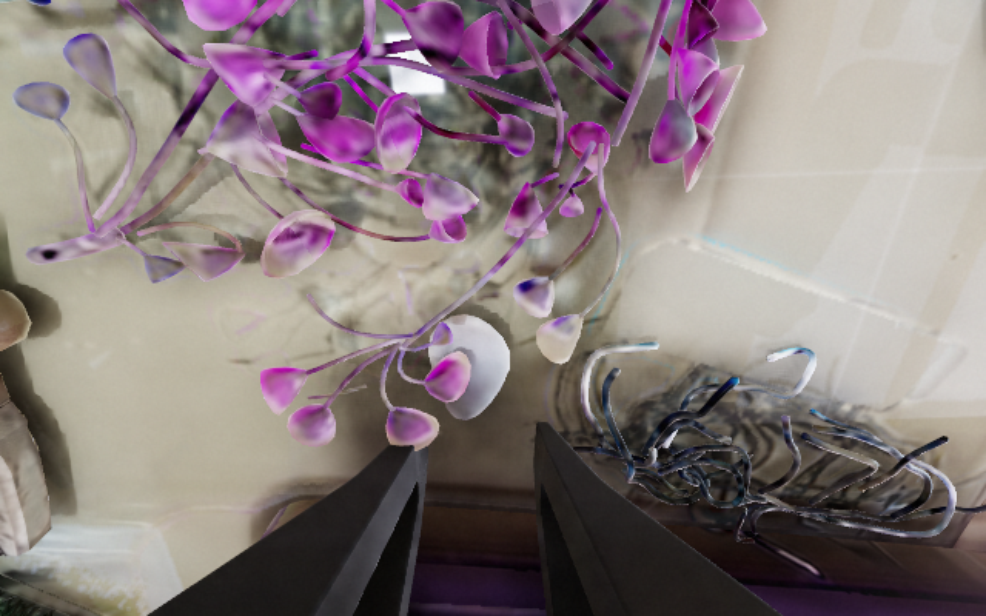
The arm's lateral step to align the jaws with the surface at x=128, y=488 is 107 mm to the left.
In the left-right direction, the wire at x=595, y=422 is displaced from the claw by 31 mm to the right.
Measured sideways from the fingers, the position of the surface at x=880, y=488 is 122 mm to the right.
The along-axis distance from the fingertips to the wire at x=595, y=422 works out to 7 mm.
